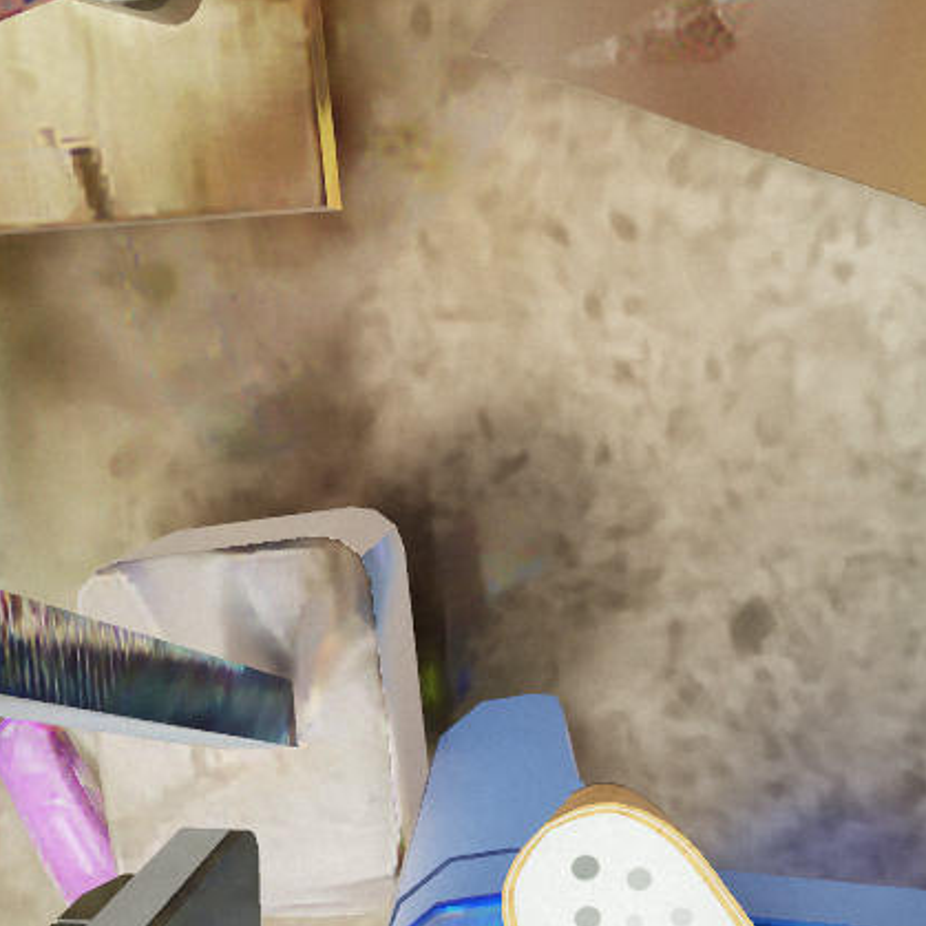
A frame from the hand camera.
Q1. How far does the camera sit from pixel (516, 863)? (Unit: centimetres) No need to be exact.
A1. 38 centimeters

Q2. What's the fingertip-to-target distance if the target is pixel (600, 814)? (Unit: centimetres) No need to be exact.
A2. 23 centimeters

Q3. By how much, and which way, is pixel (516, 863) off to the side of the gripper? (Unit: centimetres) No need to be exact.
A3. left 5 centimeters

